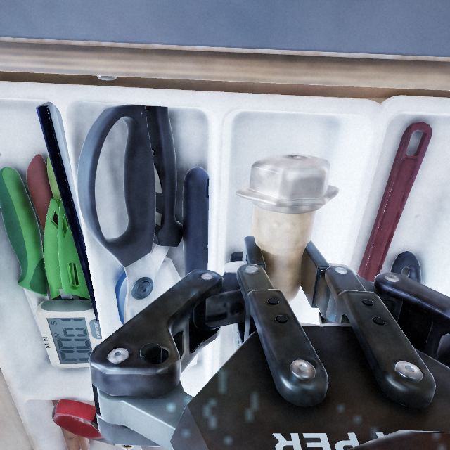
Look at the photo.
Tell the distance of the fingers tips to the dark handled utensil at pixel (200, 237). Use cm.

7.9 centimeters.

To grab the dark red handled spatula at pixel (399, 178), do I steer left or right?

Right.

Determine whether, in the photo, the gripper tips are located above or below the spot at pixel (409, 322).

Above.

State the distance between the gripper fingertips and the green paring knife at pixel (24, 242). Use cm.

20.6 centimeters.

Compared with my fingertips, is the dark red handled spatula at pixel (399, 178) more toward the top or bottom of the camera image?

Top.

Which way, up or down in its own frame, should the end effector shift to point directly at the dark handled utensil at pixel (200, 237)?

Down.

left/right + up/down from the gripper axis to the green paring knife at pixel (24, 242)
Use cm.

Left by 19.0 centimeters / down by 2.4 centimeters.

